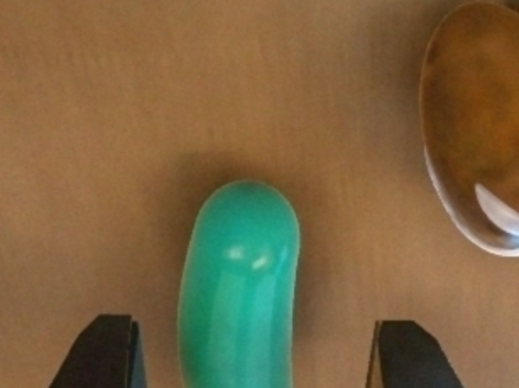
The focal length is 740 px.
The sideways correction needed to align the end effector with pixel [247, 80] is 2mm left.
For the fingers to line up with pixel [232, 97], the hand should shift 5mm left.
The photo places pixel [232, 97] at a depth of 140mm.
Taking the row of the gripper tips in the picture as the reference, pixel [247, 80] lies above it.
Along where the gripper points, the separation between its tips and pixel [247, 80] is 16mm.
